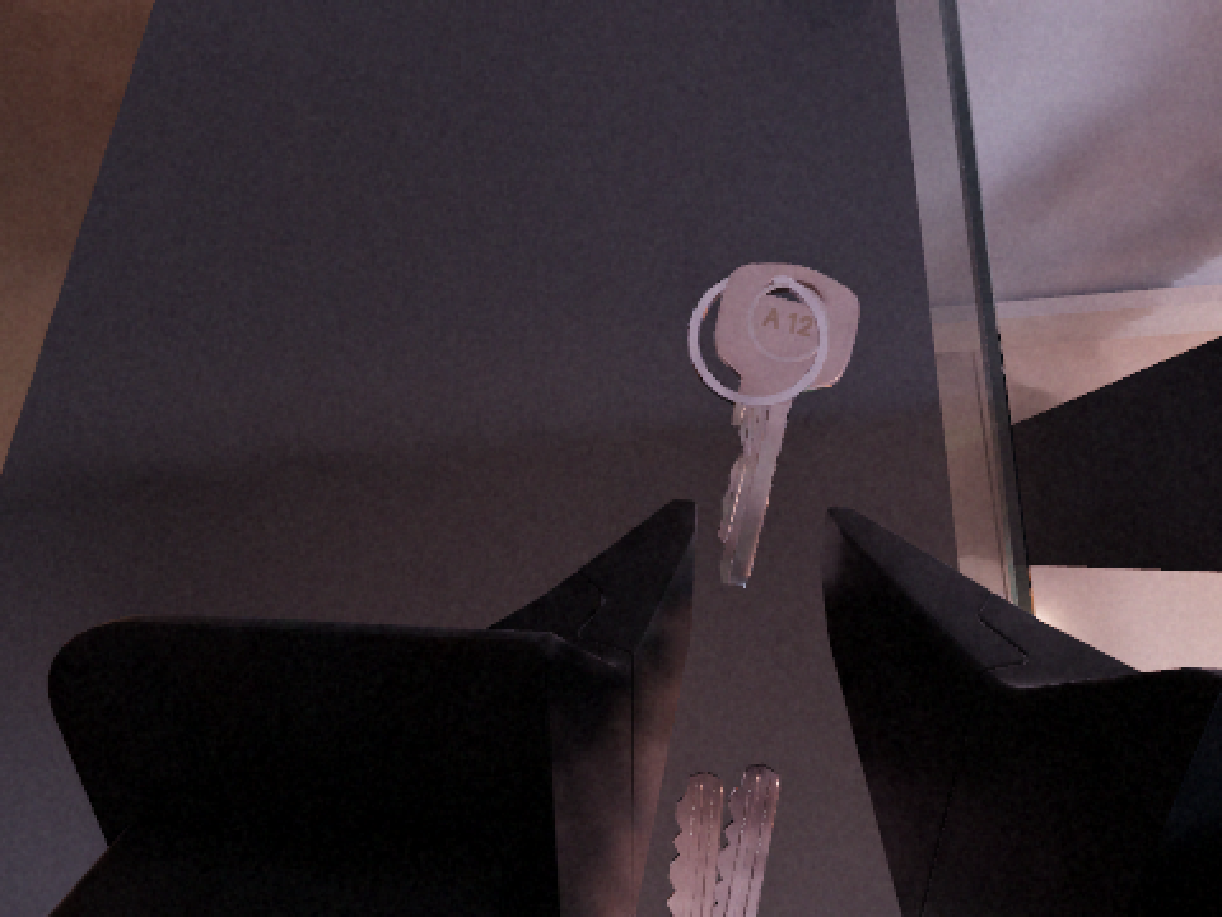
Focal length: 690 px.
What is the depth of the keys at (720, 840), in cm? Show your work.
Actual span ≈ 1.6 cm
Endpoints: (674, 836), (768, 845)
Span in pixels = √((768 − 674)² + (845 − 836)²) = 94 px
Depth = focal length × actual span ÷ span in pixels = 690 × 1.6 ÷ 94 = 11.7 cm
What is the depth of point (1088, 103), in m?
0.36
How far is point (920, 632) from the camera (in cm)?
7.1
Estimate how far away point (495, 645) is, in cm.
3.7
